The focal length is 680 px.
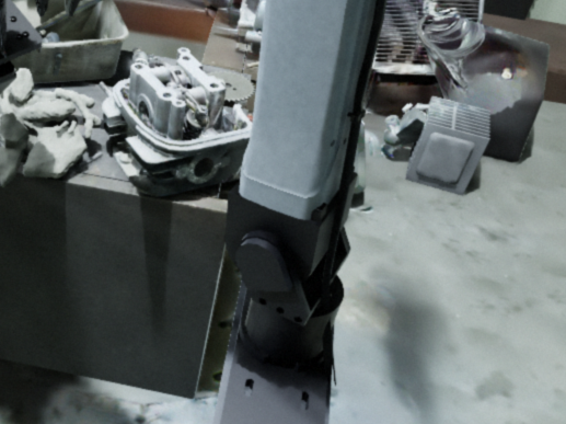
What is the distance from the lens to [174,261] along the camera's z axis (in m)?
0.717

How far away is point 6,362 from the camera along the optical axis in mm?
853

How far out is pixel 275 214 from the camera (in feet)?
1.391

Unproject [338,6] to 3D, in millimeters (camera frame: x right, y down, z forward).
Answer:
(26, -102, 346)

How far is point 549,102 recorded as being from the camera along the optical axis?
66.87 inches

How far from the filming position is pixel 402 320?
1.063m

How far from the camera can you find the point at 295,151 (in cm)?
40.0

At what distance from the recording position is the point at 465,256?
1207 mm

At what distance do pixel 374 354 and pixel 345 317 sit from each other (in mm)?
73

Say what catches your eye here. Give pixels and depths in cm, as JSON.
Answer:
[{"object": "crumpled rag", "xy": [26, 132], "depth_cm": 65.1}]

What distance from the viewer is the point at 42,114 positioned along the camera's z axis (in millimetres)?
655

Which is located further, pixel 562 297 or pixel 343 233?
pixel 562 297

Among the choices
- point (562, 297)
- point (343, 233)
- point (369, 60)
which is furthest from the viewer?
point (562, 297)

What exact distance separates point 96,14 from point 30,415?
51.8cm

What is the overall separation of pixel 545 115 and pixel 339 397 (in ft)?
3.254

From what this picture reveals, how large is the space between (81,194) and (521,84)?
0.955 meters

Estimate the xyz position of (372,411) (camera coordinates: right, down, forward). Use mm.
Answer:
(114, 263, 925)
